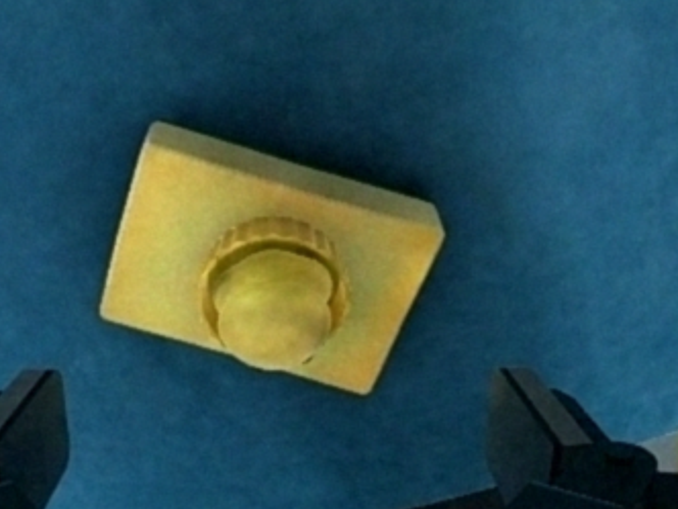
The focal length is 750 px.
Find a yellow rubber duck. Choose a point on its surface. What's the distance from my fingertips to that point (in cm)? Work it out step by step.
Where the fingertips would meet: pixel (276, 404), depth ~ 15.1 cm
Yellow rubber duck: pixel (288, 307), depth ~ 20.6 cm
Forward = object depth - fingertip depth = 20.6 - 15.1 = 5.5 cm
Right of the fingertips ~ 0.4 cm
Down from the fingertips ~ -1.4 cm
Straight-line distance = sqrt(forward**2 + right**2 + down**2) = sqrt(5.5**2 + 0.4**2 + (-1.4)**2) = 5.7 cm
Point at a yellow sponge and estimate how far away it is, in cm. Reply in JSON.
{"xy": [382, 272], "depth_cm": 23.8}
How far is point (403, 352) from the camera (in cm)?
28.7
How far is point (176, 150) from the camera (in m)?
0.22
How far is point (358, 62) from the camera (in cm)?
23.0
